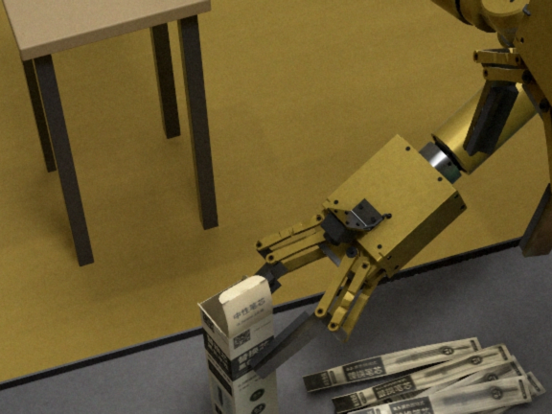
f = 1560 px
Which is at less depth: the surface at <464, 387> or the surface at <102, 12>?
The surface at <464, 387>

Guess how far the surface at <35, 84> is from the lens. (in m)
About 2.92 metres

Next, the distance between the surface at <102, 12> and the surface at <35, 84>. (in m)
About 0.45 metres

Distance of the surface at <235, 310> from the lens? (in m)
About 1.29 metres

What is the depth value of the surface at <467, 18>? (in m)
About 1.41 metres

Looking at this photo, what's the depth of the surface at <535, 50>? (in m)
About 1.09 metres

